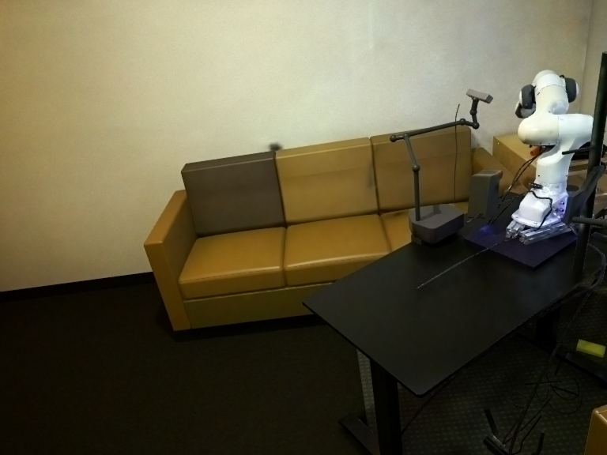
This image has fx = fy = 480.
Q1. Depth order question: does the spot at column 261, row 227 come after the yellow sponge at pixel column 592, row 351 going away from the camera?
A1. Yes.

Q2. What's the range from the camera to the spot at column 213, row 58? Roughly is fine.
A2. 274 cm.

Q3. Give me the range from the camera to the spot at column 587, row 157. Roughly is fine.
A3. 247 cm.

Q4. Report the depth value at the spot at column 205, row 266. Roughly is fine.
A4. 265 cm.

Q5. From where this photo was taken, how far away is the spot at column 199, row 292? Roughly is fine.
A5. 262 cm.

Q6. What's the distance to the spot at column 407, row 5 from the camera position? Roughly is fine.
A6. 262 cm.

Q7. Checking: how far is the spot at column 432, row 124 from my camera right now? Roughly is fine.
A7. 293 cm.

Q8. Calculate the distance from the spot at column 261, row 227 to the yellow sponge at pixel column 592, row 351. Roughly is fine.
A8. 188 cm.

